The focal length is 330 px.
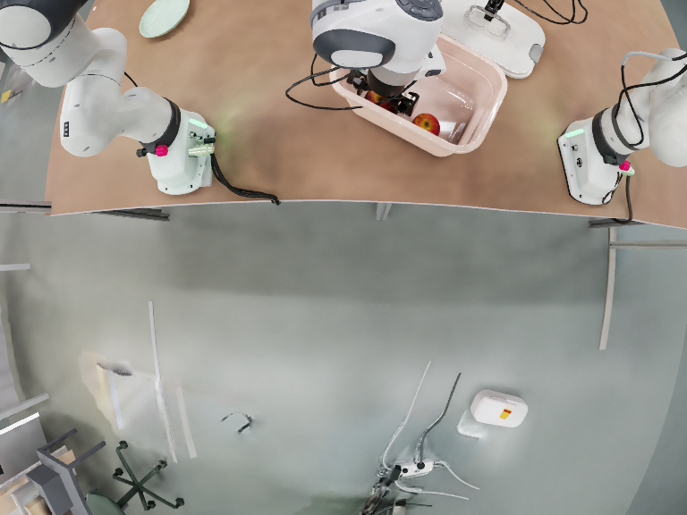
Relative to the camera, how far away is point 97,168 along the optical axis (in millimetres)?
788

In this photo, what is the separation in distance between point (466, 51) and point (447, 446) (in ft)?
5.488

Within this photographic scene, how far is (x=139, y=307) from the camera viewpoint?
156.2 cm

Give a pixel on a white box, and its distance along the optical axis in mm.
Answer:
(486, 404), 1318 mm

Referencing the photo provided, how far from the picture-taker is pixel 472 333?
1.404m

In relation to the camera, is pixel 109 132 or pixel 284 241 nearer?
pixel 109 132

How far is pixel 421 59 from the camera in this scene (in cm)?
42.3

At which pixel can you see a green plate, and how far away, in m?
(160,16), 0.753 m

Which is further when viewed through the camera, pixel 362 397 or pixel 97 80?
pixel 362 397

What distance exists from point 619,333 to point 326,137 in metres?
1.813

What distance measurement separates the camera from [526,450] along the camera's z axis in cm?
138.7

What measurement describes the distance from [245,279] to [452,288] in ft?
3.128

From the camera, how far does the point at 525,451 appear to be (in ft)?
4.554

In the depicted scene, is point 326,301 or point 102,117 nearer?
point 102,117

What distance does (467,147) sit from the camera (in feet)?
1.813

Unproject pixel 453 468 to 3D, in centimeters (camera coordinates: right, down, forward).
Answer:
(58.4, 112.3, 142.8)

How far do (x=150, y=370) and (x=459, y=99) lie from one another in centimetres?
193.0

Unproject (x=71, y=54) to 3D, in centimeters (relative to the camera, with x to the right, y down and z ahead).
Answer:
(-36.5, -27.2, 26.9)

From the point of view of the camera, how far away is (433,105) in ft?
2.275
